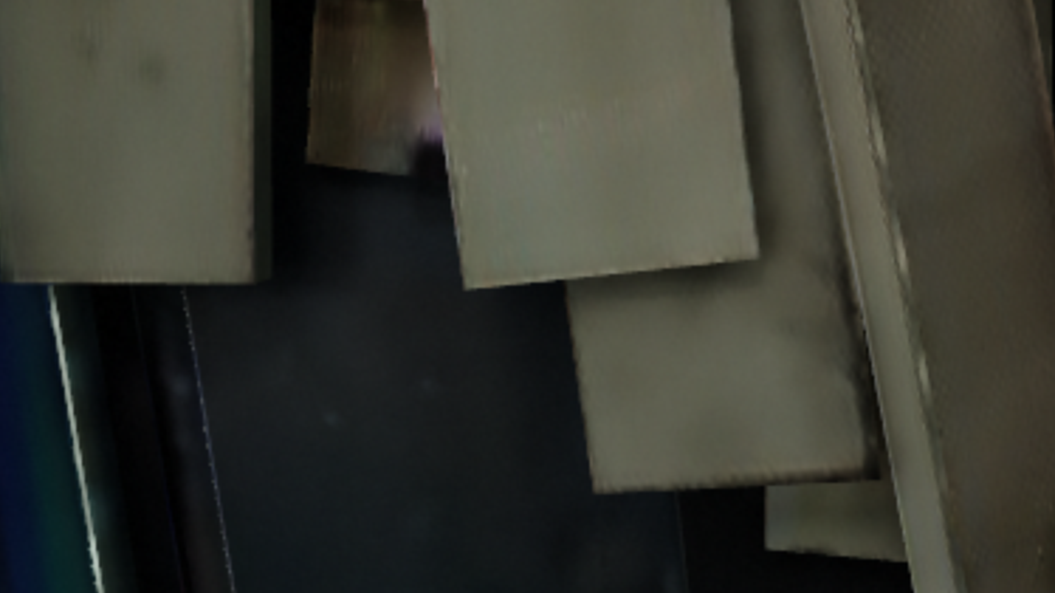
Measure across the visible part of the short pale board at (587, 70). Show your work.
Actual span ≈ 6.2 cm
Opposite edges: (437, 89), (735, 53)
Apparent span = √((735 - 437)² + (89 - 53)²) = 300 px
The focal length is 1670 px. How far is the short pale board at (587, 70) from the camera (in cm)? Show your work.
Depth = focal length · actual span / apparent span = 1670 · 6.2 / 300 = 34.5 cm
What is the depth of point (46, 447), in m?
0.40
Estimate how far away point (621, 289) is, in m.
0.36
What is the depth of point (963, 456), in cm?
35.7
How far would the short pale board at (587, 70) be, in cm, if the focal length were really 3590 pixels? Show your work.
Depth = focal length · actual span / apparent span = 3590 · 6.2 / 300 = 74.2 cm
